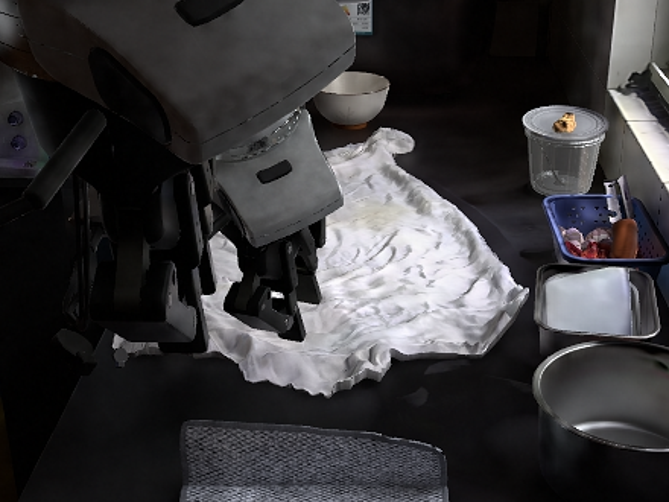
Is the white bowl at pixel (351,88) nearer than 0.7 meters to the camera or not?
no
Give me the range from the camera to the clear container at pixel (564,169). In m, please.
roughly 1.223 meters
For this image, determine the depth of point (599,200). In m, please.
roughly 1.105 meters
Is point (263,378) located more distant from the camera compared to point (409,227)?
no
